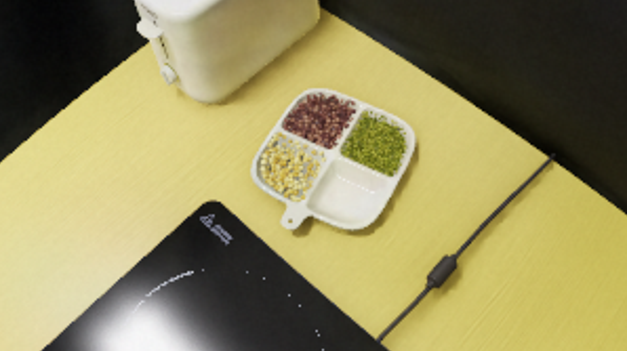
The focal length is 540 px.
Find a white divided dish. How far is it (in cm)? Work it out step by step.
Position in the image: (356, 204)
Edge pixels: (269, 133), (389, 198)
Apparent size = √((389 - 269)² + (198 - 133)²) = 136 px
Real size ≈ 16.6 cm
Depth = focal length · real size / apparent size = 540 · 16.6 / 136 = 65.9 cm
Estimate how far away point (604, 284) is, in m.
0.540
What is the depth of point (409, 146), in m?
0.637
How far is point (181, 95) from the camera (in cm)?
72.6
